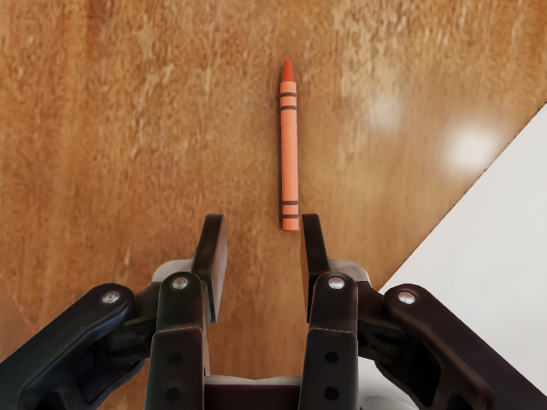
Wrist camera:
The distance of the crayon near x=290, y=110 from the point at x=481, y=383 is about 0.151 m.
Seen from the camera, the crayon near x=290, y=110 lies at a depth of 0.209 m.
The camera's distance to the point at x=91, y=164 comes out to 0.219 m.
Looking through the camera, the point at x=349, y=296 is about 0.114 m away.
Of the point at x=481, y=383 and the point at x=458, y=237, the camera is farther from the point at x=458, y=237.
